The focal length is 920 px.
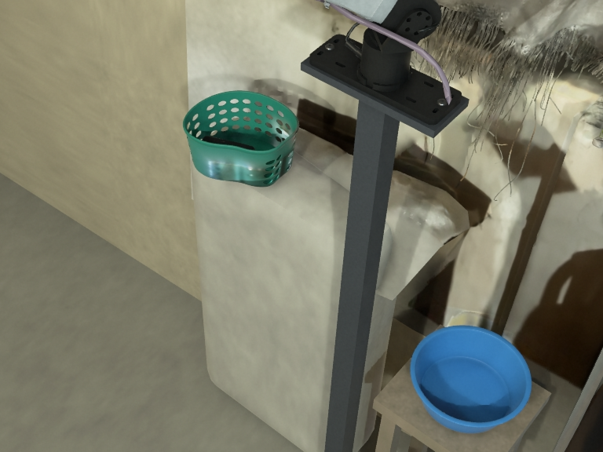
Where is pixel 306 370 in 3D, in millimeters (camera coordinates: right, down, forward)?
(11, 309, 1954)

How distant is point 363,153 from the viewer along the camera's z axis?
1267 mm

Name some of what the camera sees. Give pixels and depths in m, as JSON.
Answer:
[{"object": "green plastic basket", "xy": [222, 168], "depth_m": 1.661}, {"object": "blue basin", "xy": [460, 369], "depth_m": 1.791}]

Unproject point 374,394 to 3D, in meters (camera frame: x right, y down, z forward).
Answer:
(0.163, 0.379, 2.066)

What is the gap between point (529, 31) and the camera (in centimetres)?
135.9

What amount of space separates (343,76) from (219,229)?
72.6 cm

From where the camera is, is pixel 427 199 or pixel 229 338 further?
pixel 229 338

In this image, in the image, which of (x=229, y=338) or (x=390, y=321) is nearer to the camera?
(x=390, y=321)

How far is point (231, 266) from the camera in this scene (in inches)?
74.89

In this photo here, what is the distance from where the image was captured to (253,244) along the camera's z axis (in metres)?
1.791

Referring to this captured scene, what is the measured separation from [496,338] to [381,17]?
869mm

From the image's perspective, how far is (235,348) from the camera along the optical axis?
211.9 cm

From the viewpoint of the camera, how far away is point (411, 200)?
161.1 cm

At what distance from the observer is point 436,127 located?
113.1cm

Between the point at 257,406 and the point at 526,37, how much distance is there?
47.20 inches

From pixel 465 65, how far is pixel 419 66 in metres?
0.099

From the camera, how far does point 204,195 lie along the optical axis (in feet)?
5.917

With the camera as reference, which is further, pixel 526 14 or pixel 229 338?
pixel 229 338
